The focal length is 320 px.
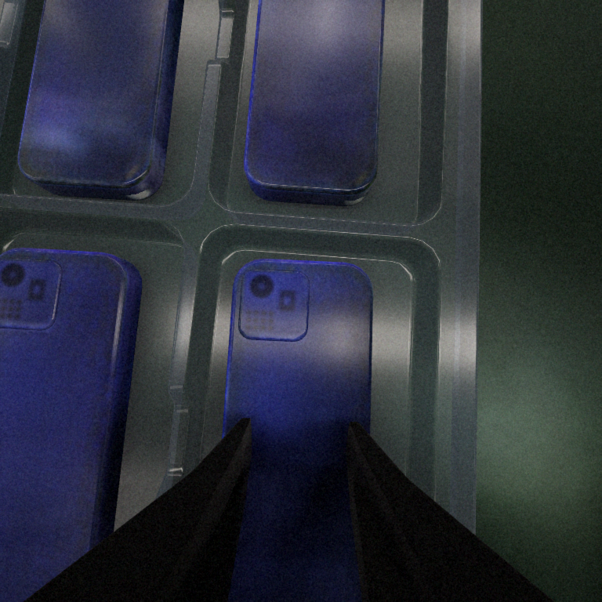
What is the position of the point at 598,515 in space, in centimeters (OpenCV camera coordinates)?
(11.4, 8.2, 12.1)

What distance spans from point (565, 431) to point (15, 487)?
0.20 metres

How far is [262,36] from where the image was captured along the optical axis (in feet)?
0.41

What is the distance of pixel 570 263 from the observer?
0.431ft

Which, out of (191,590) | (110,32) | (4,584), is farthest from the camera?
(110,32)

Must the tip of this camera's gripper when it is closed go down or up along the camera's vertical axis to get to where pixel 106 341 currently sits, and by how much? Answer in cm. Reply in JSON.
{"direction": "up", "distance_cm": 3.1}

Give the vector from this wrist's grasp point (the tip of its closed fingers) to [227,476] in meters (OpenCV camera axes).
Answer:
(-0.017, -0.004, -0.032)

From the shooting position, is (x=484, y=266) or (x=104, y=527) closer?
(x=104, y=527)

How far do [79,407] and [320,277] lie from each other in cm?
9.6

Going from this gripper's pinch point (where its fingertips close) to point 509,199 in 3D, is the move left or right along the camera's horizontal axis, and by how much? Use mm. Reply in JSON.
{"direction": "right", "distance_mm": 89}

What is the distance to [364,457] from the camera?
81mm

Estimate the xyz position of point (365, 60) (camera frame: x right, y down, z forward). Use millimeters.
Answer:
(25, -95, 124)

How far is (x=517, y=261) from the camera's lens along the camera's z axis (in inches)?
5.17

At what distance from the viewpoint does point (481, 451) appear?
0.404ft

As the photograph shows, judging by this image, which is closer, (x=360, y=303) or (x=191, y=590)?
(x=191, y=590)

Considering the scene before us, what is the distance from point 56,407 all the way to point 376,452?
108 mm

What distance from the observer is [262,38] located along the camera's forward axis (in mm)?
125

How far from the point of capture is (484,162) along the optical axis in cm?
13.6

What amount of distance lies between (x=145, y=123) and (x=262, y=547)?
158mm

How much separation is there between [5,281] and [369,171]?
0.455 ft

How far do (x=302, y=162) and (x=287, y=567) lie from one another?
14.1 cm

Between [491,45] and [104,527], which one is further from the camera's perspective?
[491,45]

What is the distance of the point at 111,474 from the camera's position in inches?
4.42

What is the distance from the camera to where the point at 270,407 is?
0.11 metres

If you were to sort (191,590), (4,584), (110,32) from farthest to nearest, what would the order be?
(110,32)
(4,584)
(191,590)

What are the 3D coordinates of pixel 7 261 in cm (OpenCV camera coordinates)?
(-10.6, -1.4, 11.4)

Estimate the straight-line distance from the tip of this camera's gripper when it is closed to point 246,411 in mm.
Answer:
20
